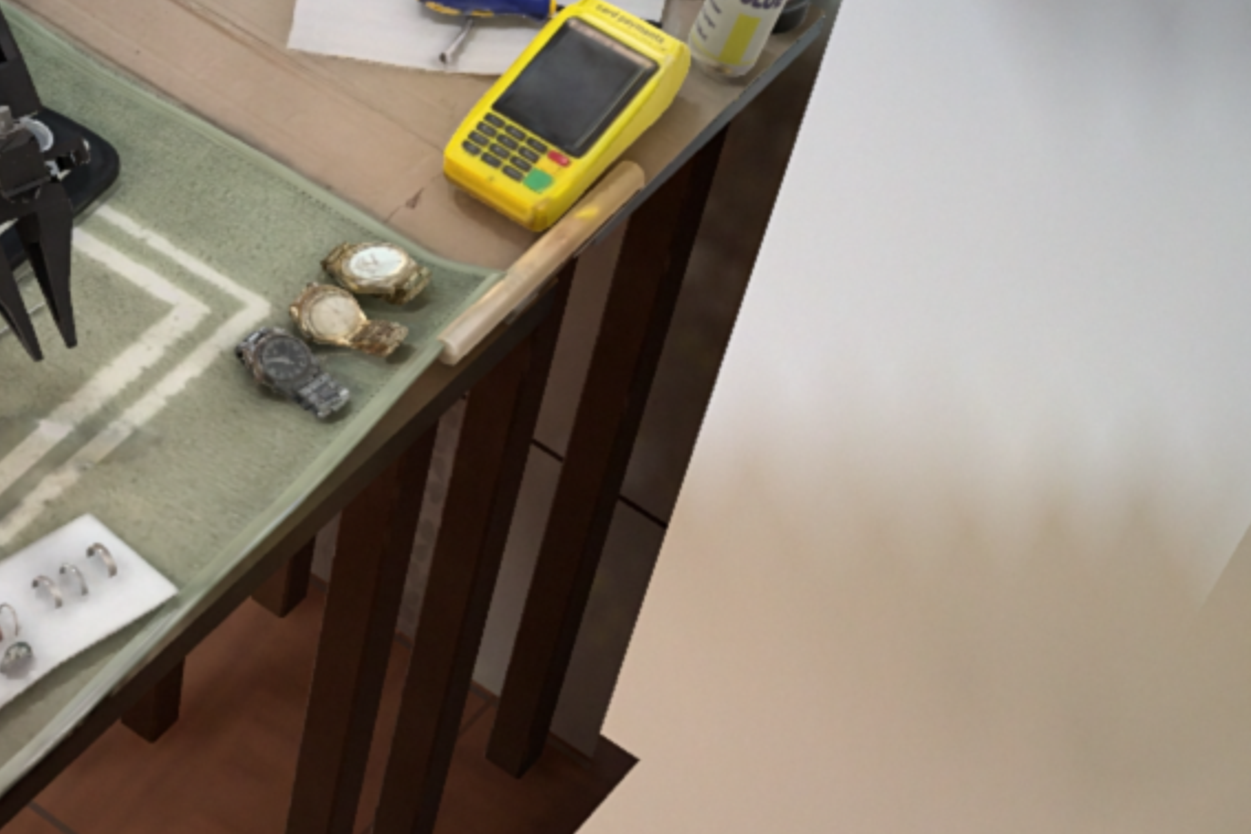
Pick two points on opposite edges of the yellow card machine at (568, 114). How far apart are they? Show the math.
True span ≈ 8.6 cm
Opposite edges: (512, 64), (615, 157)
Apparent span = √((615 − 512)² + (157 − 64)²) = 139 px
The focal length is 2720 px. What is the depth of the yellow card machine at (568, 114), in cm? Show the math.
Depth = focal length × true span / apparent span = 2720 × 8.6 / 139 = 168.3 cm
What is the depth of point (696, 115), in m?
1.71
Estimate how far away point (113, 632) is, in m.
1.41
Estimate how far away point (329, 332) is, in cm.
156.1
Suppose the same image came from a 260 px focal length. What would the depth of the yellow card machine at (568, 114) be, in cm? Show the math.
Depth = focal length × true span / apparent span = 260 × 8.6 / 139 = 16.1 cm
